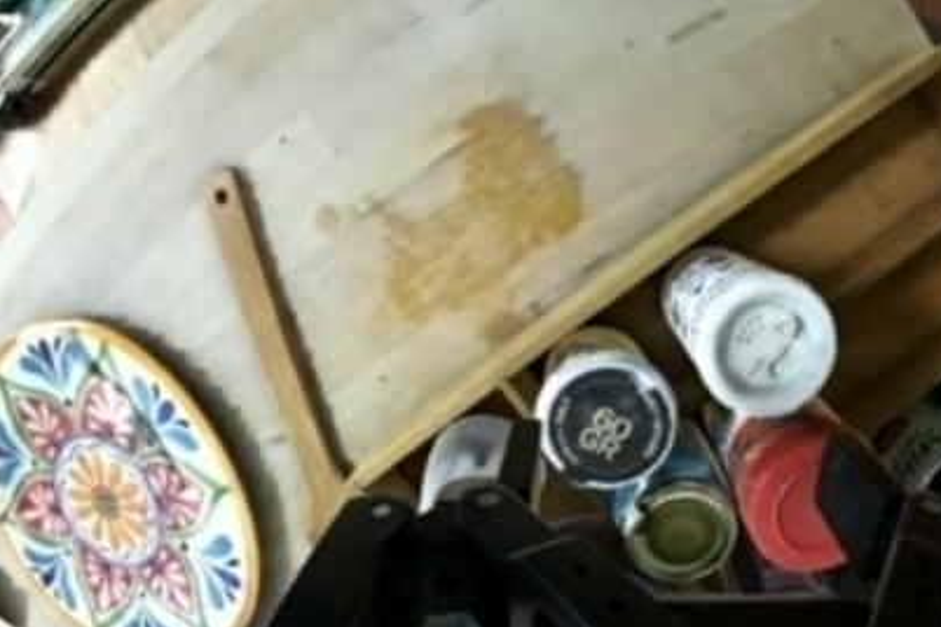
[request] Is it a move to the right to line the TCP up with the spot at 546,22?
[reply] no
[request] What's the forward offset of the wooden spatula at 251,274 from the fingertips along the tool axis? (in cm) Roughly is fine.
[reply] 17 centimetres
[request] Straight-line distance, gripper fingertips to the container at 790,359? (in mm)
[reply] 71 millimetres
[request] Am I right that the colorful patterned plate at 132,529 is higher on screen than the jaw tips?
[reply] no
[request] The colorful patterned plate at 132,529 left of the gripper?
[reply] yes
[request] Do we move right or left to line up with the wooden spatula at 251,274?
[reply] left
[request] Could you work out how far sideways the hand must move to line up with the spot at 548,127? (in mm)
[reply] 41 millimetres to the left
